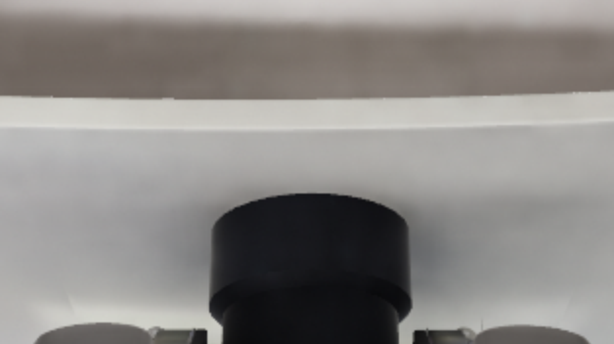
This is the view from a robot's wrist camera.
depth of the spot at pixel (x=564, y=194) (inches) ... 6.8
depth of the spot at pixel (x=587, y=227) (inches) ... 7.2
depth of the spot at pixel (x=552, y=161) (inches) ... 6.4
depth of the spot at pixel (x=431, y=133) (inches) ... 6.2
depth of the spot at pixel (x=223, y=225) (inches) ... 6.9
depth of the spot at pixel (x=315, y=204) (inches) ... 6.7
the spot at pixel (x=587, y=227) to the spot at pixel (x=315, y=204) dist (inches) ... 1.5
